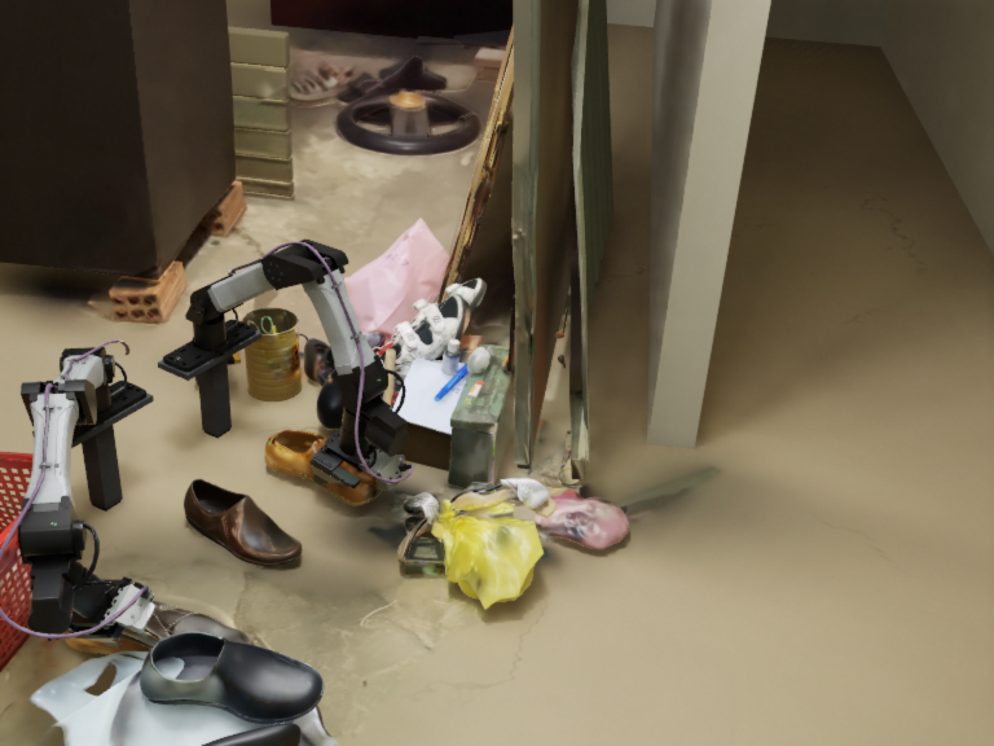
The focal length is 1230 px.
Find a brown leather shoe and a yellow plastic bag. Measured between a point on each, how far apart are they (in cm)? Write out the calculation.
Brown leather shoe: at (250, 535), depth ≈ 218.9 cm
Yellow plastic bag: at (495, 547), depth ≈ 211.1 cm
Difference in the image plane ≈ 43.6 cm
Depth difference = 218.9 − 211.1 = 7.8 cm
Distance = √(difference in the image plane² + depth difference²) = √(43.6² + 7.8²) = 44.3 cm
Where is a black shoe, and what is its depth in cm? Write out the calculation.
Position in the image: (287, 690)
Edges: (145, 660), (322, 696)
Size in the image = √((322 − 145)² + (696 − 660)²) = 181 px
Actual size ≈ 24.5 cm
Depth = focal length × actual size ÷ size in the image = 1230 × 24.5 ÷ 181 = 166.5 cm
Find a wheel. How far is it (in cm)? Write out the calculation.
Position in the image: (364, 123)
Edges: (336, 121), (481, 121)
Size in the image = 481 − 336 = 145 px
Actual size ≈ 47.5 cm
Depth = focal length × actual size ÷ size in the image = 1230 × 47.5 ÷ 145 = 402.9 cm
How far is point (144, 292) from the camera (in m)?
2.894
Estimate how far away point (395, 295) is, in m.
2.831
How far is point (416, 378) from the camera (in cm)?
251.8
